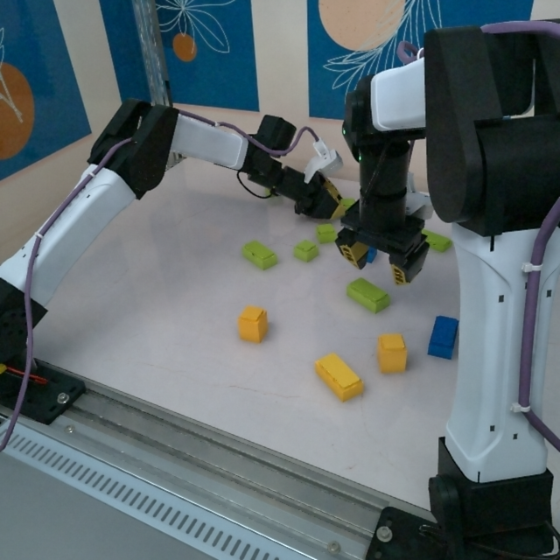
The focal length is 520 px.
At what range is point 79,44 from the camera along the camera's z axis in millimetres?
1062

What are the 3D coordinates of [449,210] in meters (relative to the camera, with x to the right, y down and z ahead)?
(0.109, -0.045, 0.336)

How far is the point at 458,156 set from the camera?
31.4 centimetres

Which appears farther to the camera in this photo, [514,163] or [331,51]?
[331,51]

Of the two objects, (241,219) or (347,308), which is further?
(241,219)

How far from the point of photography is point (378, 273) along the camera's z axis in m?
0.878

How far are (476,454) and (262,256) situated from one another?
56.4 centimetres

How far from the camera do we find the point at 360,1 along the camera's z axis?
99.2cm

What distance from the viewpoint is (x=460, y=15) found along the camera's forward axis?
0.929 meters

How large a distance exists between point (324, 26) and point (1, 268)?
2.517 ft

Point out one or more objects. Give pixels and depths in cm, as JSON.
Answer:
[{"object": "small yellow-orange toy brick", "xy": [388, 360], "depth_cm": 67.9}, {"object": "long yellow toy brick", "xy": [326, 365], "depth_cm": 67.7}, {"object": "long green toy brick", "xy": [378, 297], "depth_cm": 78.5}, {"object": "long blue toy brick", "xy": [444, 337], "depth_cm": 70.7}, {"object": "small green toy brick", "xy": [304, 249], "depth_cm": 90.6}]

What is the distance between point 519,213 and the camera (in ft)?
1.096

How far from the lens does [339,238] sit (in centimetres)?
69.8

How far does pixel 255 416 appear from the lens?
647 mm

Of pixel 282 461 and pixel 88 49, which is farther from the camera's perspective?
pixel 88 49

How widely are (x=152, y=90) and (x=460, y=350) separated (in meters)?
1.110

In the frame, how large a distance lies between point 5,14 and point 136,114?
0.374 metres

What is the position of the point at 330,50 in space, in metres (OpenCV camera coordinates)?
(0.103, -0.471, 1.068)
